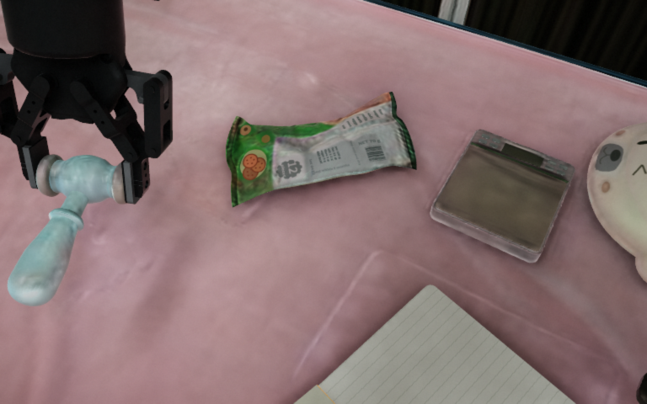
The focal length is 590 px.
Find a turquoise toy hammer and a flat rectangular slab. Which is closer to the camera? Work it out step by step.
Turquoise toy hammer: at (39, 278), depth ~ 40.0 cm
Flat rectangular slab: at (510, 204), depth ~ 57.3 cm
Comparison: 40.0 < 57.3
Closer to the camera: turquoise toy hammer
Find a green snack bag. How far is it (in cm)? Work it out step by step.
Location: (298, 158)
Edges: (227, 163), (406, 126)
Size in pixels = sqrt((406 - 227)**2 + (163 - 126)**2) = 183 px
Actual size ~ 19.2 cm
Depth = focal length * actual size / size in pixels = 590 * 19.2 / 183 = 61.9 cm
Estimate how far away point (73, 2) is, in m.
0.364
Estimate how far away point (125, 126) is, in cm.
43.0
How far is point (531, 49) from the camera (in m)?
0.753
